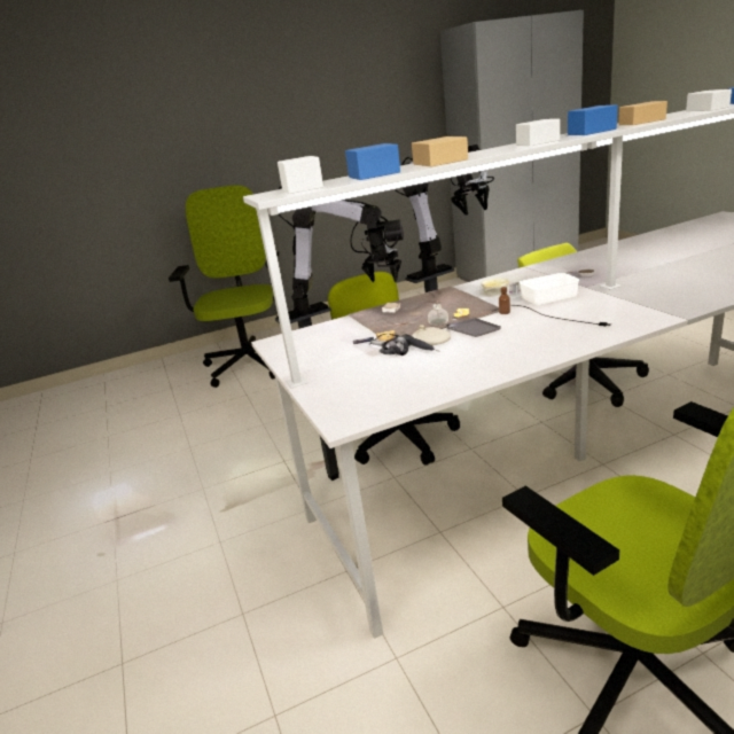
From the camera's viewpoint, the farther of the white container at x=536, y=294 and point x=557, y=672 is the white container at x=536, y=294.
The dark tray at x=479, y=329 lies at a distance from the black handpiece at x=390, y=344 of about 0.31 m.
The estimated depth of the black handpiece at x=390, y=344 from the camera is 1.93 m.
Between point x=20, y=647 and the white container at x=536, y=294, the distance is 2.16 m.
The range from the camera to the dark tray at x=479, y=329 is 1.99 m.
Between point x=299, y=715 and point x=557, y=672, the distance is 0.74 m.
Point x=299, y=715 has a depth from the camera of 1.67 m.
Relative to the camera, point x=690, y=715 sits at a depth of 1.53 m.
